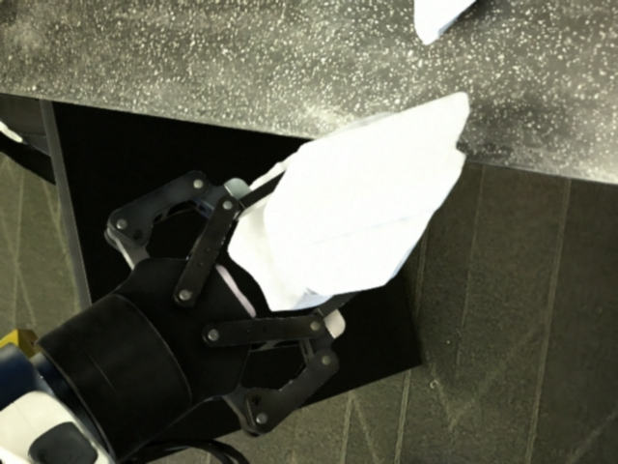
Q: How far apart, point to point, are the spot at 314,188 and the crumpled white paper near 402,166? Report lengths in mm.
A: 48 mm
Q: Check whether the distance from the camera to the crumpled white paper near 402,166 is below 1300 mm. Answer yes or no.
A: yes
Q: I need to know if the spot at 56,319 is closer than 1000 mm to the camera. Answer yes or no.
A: no
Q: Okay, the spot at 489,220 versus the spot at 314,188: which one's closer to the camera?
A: the spot at 314,188
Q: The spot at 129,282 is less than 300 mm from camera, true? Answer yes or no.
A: no
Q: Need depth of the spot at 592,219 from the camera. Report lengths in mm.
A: 1477 mm
